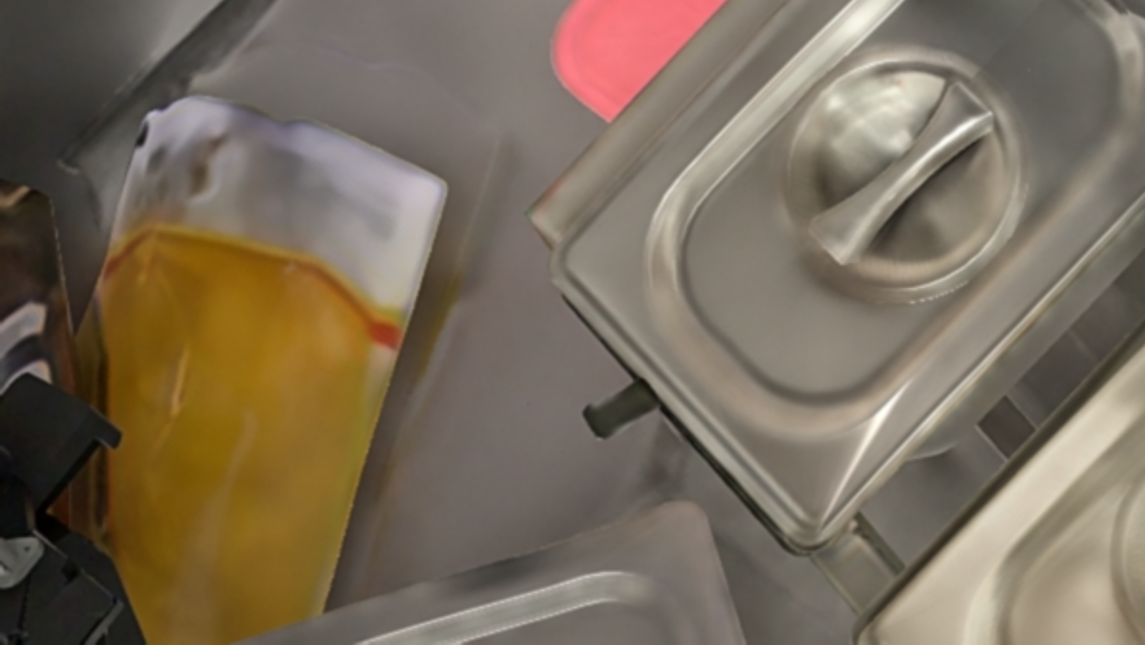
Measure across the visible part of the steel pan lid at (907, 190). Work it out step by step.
Actual size ~ 11.2 cm
Edges: (750, 40), (1041, 318)
Size in pixels = sqrt((1041 - 750)**2 + (318 - 40)**2) = 402 px
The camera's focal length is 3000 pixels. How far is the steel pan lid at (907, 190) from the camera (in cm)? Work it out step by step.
Distance = focal length * actual size / size in pixels = 3000 * 11.2 / 402 = 83.6 cm
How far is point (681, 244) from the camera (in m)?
0.82
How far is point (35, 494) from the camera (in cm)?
83.0
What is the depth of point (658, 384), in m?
0.81
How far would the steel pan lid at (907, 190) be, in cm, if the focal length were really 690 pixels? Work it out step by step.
Distance = focal length * actual size / size in pixels = 690 * 11.2 / 402 = 19.2 cm
